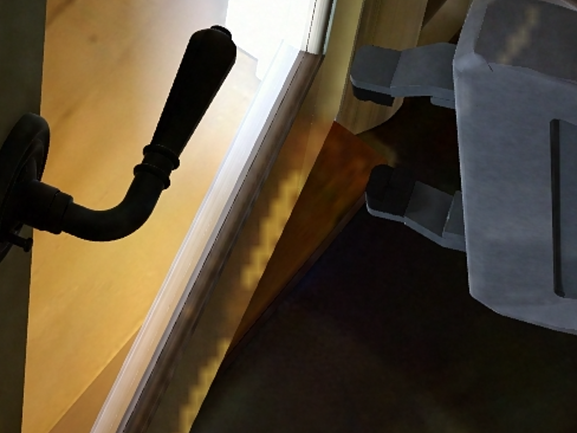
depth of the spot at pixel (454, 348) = 2.33 metres
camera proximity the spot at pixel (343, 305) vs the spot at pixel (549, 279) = the spot at pixel (549, 279)
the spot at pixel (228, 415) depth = 2.28 metres
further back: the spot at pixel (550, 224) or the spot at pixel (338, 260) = the spot at pixel (338, 260)
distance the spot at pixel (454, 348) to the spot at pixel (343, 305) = 0.09 metres
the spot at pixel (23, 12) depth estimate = 1.18 metres
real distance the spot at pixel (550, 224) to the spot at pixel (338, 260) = 1.11 metres
